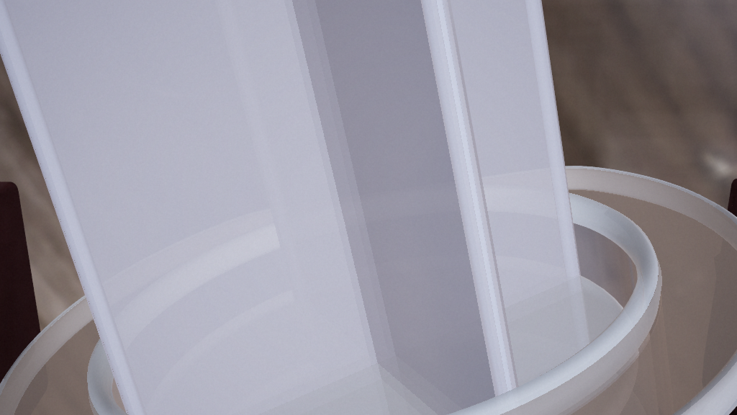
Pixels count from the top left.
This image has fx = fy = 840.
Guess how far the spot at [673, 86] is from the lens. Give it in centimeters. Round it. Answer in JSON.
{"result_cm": 11}
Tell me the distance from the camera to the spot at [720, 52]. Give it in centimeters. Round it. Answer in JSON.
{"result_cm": 10}
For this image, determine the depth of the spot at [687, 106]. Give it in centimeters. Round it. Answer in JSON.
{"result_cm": 11}
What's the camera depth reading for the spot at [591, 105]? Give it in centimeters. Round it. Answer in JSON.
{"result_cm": 11}
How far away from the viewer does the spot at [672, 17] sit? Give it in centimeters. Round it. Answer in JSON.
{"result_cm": 10}
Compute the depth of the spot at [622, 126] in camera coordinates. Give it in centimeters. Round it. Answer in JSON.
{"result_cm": 11}
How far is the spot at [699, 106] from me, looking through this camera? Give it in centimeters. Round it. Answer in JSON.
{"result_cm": 11}
